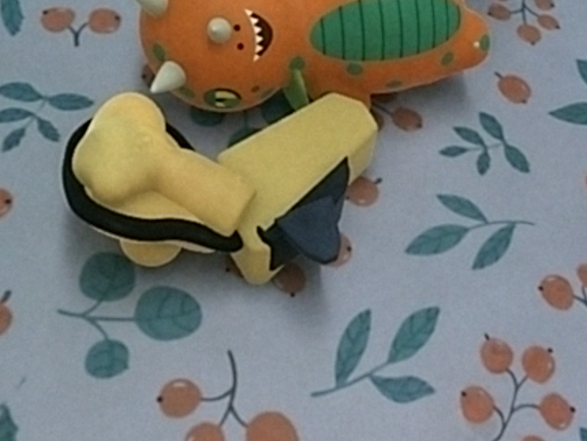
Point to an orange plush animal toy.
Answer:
[238, 30]

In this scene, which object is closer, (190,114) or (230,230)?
(230,230)

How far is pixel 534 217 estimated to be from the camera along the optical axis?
520 mm

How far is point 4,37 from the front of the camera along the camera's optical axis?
0.575 m

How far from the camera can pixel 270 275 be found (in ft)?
1.545

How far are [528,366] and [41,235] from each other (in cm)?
28.3

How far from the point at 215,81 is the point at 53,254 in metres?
0.132

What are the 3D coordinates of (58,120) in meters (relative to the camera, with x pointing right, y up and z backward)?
(-0.141, 0.059, -0.537)

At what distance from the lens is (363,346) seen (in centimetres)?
45.5

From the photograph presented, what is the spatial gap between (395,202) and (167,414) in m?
0.192

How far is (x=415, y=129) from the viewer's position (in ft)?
1.830

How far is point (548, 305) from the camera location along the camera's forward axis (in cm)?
48.0

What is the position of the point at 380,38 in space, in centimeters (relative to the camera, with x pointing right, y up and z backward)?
(5.2, 10.6, -49.7)

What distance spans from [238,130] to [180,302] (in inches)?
5.19

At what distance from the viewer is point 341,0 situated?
1.615ft

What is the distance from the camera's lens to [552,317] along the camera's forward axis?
475 mm

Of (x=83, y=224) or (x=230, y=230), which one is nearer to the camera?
(x=230, y=230)
